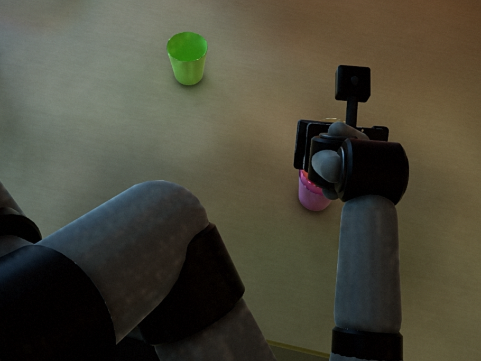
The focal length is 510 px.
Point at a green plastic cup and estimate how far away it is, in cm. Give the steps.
Pixel: (188, 56)
Edges: (182, 32), (198, 82)
Apparent size = sqrt((198 - 182)^2 + (82 - 32)^2) = 52 px
Real size ≈ 10.1 cm
Distance = focal length * real size / apparent size = 510 * 10.1 / 52 = 99.1 cm
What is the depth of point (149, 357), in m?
1.244
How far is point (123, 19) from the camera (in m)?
1.107
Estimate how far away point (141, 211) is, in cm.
35.3
